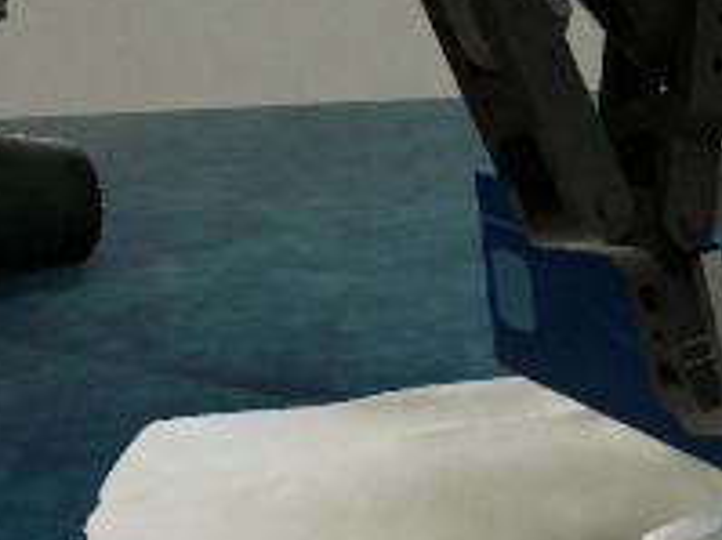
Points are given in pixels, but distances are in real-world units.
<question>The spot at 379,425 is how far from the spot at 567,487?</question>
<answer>Approximately 4.0 inches</answer>
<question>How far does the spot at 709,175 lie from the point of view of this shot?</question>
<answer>Approximately 12.4 inches</answer>
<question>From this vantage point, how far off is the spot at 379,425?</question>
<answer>Approximately 23.8 inches</answer>
